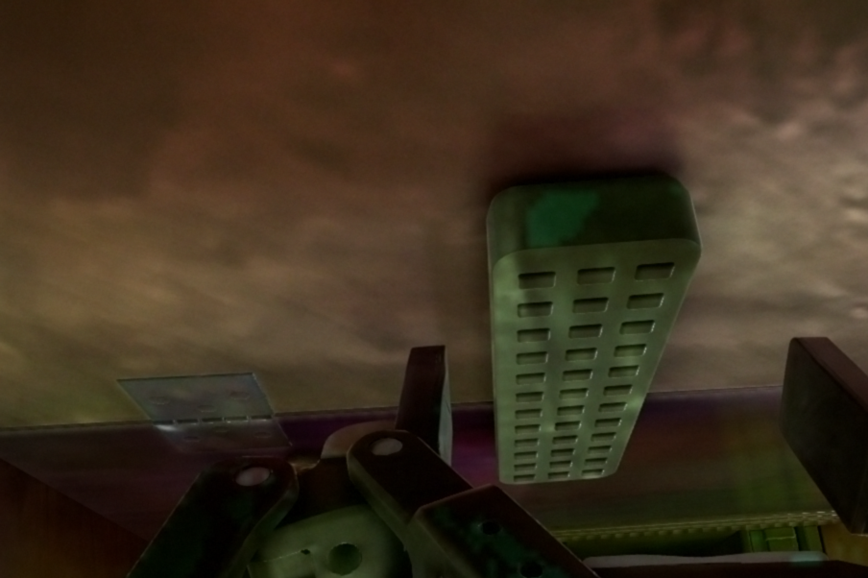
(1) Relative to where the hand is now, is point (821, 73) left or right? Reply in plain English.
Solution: Point (821, 73) is positioned to the gripper's right.
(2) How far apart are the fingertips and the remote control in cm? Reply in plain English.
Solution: From the end effector fingertips to the remote control it is 5.0 centimetres.
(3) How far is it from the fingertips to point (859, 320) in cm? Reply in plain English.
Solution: The gap from the gripper tips to point (859, 320) is around 12.3 centimetres.
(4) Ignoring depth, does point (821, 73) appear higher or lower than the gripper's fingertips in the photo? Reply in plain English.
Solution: Point (821, 73) is higher in the photo.
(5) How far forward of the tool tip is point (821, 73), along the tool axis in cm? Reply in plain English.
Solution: The along-axis distance from the fingertips to point (821, 73) works out to 1.0 centimetres.
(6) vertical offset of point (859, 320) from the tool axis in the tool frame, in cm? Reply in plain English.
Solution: For the arm to point straight at point (859, 320), its up/down shift in the end effector's frame is 2.0 centimetres down.
